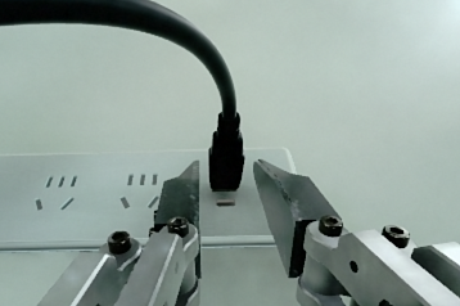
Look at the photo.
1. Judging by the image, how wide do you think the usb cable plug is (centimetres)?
Probably around 1.5 cm.
